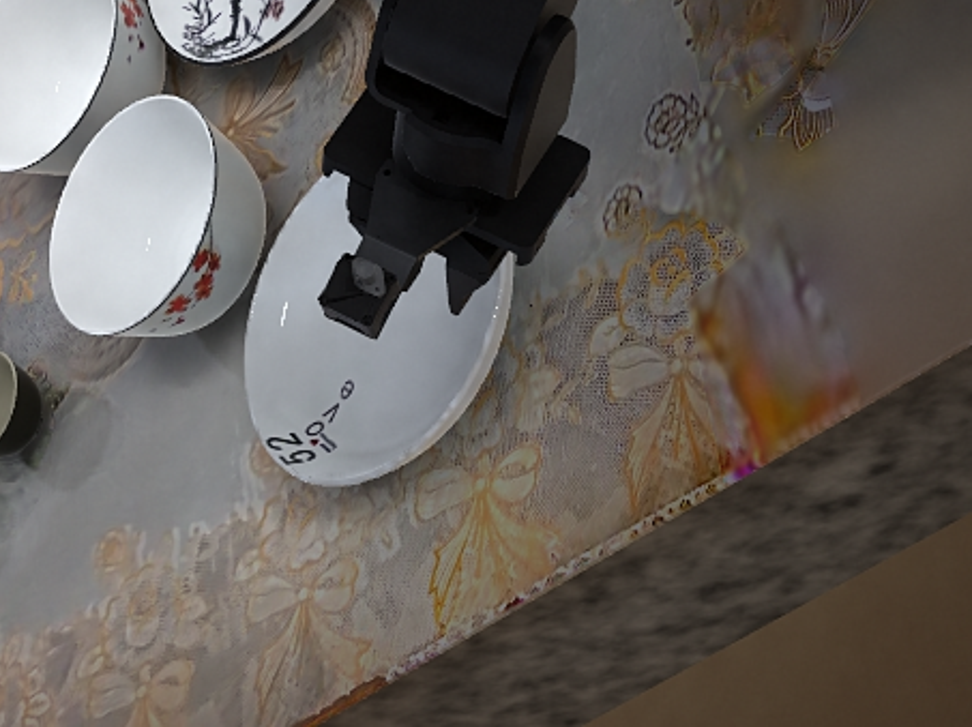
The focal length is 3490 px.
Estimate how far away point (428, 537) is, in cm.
166.3
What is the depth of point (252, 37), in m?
1.867
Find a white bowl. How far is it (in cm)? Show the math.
Location: (181, 213)
Edges: (157, 96), (157, 336)
Size in pixels = 336 - 96 = 240 px
True size ≈ 12.9 cm
Depth = focal length × true size / size in pixels = 3490 × 12.9 / 240 = 187.6 cm
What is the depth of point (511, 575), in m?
1.614
